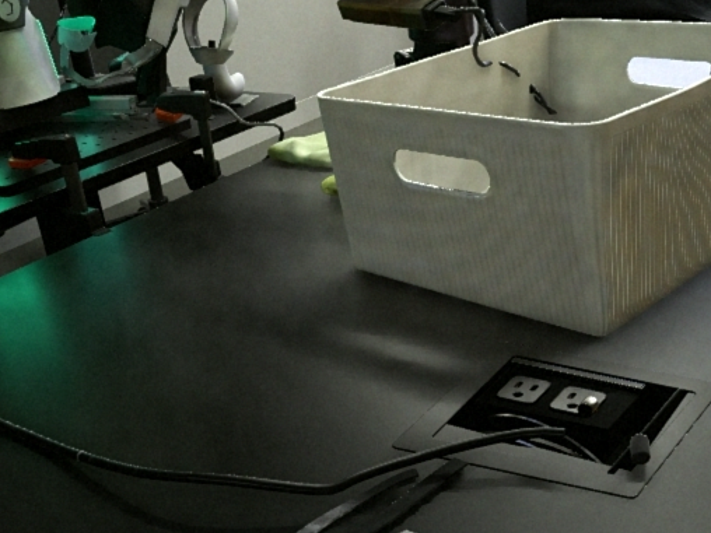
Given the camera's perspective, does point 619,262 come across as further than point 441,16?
No

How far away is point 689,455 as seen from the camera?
0.603 meters

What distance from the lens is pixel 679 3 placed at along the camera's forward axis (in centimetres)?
177.1

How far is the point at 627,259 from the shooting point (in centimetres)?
76.0

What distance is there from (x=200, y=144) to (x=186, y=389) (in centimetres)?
59.2

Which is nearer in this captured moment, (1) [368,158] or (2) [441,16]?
(1) [368,158]

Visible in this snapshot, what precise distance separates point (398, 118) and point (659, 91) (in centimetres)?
38.1

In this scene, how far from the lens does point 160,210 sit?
1176mm

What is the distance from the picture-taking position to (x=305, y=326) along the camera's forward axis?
839 mm

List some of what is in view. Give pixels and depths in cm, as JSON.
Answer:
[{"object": "vr controller", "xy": [213, 59], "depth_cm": 140.0}, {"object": "black cable", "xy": [480, 441], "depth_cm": 60.2}, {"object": "white bin", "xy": [672, 160], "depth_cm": 77.7}]

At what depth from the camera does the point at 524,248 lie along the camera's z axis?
775 mm

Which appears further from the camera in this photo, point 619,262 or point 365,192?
point 365,192

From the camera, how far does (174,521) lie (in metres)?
0.598

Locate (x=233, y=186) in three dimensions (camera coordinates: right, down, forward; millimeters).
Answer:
(-149, -96, 1235)

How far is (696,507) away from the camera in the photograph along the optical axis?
0.554m

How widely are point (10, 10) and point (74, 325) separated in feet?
1.629

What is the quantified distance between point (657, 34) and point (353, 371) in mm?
532

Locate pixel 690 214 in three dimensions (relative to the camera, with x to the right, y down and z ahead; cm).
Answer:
(28.0, -4.3, 81.9)
